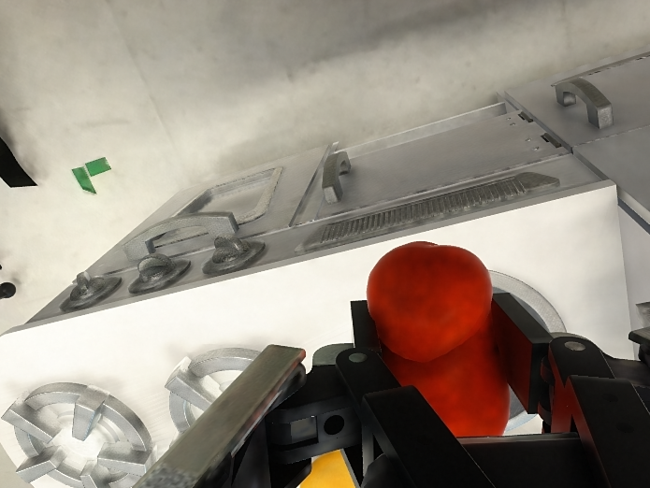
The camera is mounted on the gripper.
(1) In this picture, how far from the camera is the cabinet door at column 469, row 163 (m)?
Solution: approx. 0.45 meters
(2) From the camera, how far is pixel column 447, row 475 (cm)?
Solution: approx. 8 centimeters
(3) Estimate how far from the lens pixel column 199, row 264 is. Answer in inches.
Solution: approx. 18 inches
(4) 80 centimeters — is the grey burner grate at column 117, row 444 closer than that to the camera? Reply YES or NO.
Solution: YES
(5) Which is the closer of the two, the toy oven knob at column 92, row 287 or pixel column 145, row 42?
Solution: the toy oven knob at column 92, row 287
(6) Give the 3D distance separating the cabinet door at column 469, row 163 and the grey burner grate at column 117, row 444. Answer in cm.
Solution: approx. 42 centimeters
